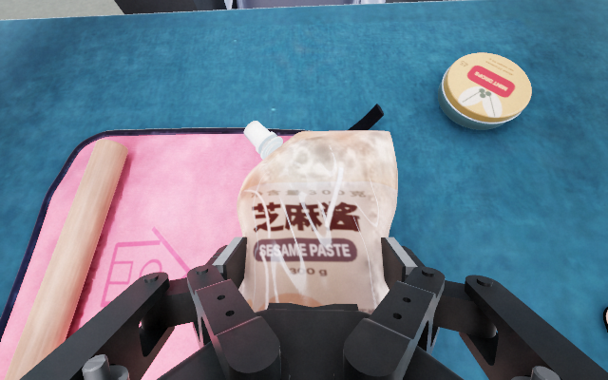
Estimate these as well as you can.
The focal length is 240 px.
Operator: For this image, determine the depth of the round tin at 455,116. Tell me briefly.
Robot: Close to 0.24m.
Operator: For this image, determine the depth of the spot at 381,218. Tell me briefly.
Robot: Close to 0.15m.
Operator: For this image, determine the depth of the spot at 534,349. Tell me briefly.
Robot: Close to 0.06m.
Operator: For this image, determine the depth of the brown wooden stick at 51,313. Tell me briefly.
Robot: Close to 0.18m.
Operator: For this image, determine the depth of the spot at 242,69. Tell me briefly.
Robot: Close to 0.28m.
Operator: For this image, determine the depth of the spot at 310,345. Tell me briefly.
Robot: Close to 0.07m.
Operator: I want to know how far the brown wooden stick at 51,313 is from the spot at 331,272. Answer in a sentence.
Robot: My estimate is 0.21m.
Operator: distance from camera to the spot at 548,96? Tell me briefly.
Robot: Around 0.25m.
